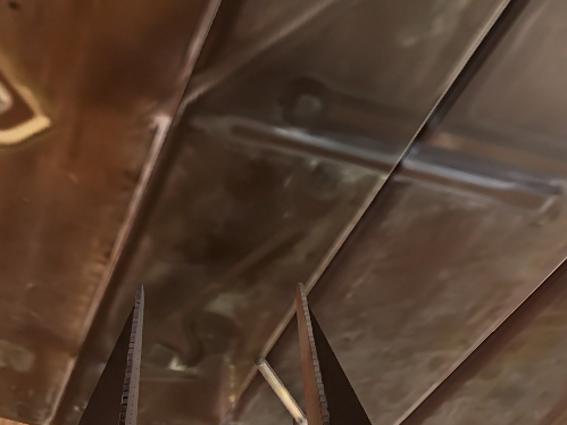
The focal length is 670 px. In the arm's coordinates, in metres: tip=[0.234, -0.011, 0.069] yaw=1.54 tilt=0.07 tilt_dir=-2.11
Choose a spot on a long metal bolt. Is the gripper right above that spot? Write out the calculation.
Long metal bolt: pixel (297, 410)
Spot straight below the gripper: (236, 16)
Gap right in the picture ≈ 0.033 m
Gap up in the picture ≈ -0.198 m
Picture right, in the arm's axes = (cos(yaw), sin(yaw)) = (cos(1.54), sin(1.54)) = (0.031, 1.000)
Picture up, in the arm's axes = (-sin(yaw), cos(yaw)) = (-1.000, 0.031)
Move = gap right × picture right + gap up × picture up = 0.033 × (0.031, 1.000) + (-0.198) × (-1.000, 0.031) = (0.199, 0.027) m
Goal = tip + move = (0.234, -0.011) + (0.199, 0.027) = (0.433, 0.016) m
Distance to move = √(0.199² + 0.027²) = 0.201 m
Lined up (within 0.02 m)? 0.201 ≥ 0.02, so no
